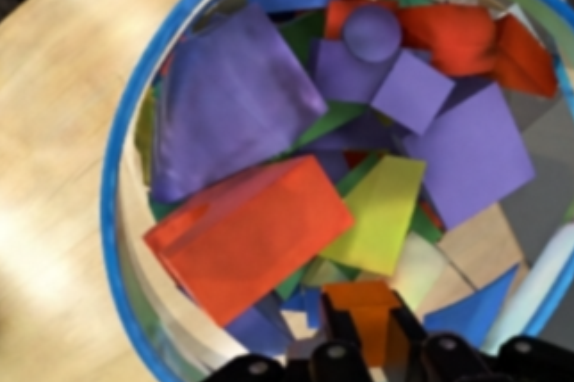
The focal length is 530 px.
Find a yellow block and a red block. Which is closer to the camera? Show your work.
Yellow block: pixel (382, 227), depth ~ 30.3 cm
Red block: pixel (209, 240), depth ~ 21.1 cm
Comparison: 21.1 < 30.3
Closer: red block
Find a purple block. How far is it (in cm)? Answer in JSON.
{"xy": [225, 90], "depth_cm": 26.9}
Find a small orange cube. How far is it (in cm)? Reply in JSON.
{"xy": [362, 295], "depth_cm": 15.3}
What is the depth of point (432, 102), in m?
0.296
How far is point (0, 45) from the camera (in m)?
0.489
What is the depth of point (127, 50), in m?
0.494
